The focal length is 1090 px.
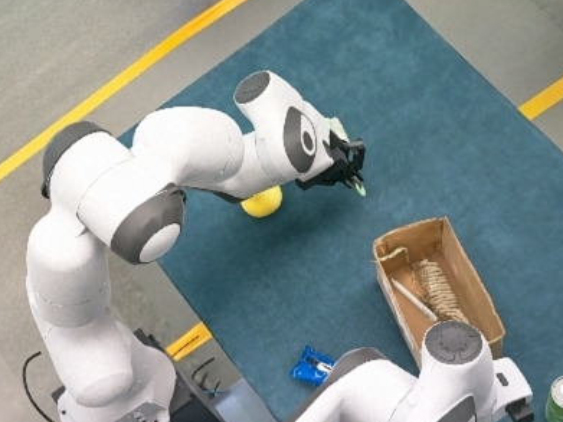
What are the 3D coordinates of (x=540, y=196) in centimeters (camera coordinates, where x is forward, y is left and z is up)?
(199.9, -46.8, 2.6)

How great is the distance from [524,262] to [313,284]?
37.7 cm

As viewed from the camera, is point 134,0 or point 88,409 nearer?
point 88,409

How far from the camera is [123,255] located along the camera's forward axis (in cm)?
137.8

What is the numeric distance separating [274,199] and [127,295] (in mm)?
958

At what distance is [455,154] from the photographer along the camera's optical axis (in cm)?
205.9

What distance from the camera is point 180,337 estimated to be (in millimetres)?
2798

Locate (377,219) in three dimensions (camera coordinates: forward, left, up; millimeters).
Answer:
(2032, -178, -16)

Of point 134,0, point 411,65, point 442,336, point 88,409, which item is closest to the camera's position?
point 442,336

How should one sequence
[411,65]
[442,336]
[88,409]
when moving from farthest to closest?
[411,65], [88,409], [442,336]

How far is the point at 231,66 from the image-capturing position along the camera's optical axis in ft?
7.275

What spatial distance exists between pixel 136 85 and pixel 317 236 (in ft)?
4.139

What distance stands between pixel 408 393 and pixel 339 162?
1.851 ft

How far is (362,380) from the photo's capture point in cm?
135.9

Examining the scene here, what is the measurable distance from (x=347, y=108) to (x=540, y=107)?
938 millimetres

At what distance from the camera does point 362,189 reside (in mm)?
1993

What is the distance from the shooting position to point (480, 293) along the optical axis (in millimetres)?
1810

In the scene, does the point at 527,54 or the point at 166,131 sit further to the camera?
the point at 527,54

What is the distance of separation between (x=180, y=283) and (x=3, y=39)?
1.539m

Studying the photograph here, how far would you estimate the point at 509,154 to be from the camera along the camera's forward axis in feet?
6.699

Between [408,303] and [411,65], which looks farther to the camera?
[411,65]

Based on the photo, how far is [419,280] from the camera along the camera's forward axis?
6.454 ft

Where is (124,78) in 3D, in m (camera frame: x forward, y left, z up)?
(3.143, 0.456, 0.385)
